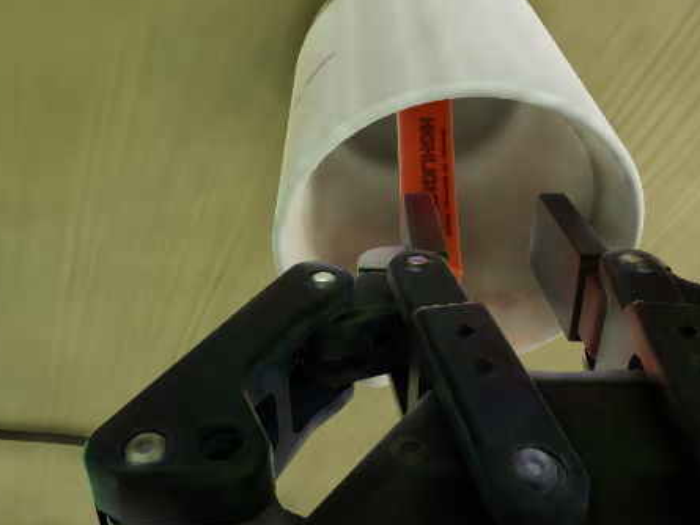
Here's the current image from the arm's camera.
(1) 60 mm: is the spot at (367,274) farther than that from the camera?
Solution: Yes
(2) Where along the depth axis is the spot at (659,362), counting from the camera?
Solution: Its depth is about 92 mm.
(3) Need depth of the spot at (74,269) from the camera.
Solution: Looks like 311 mm.
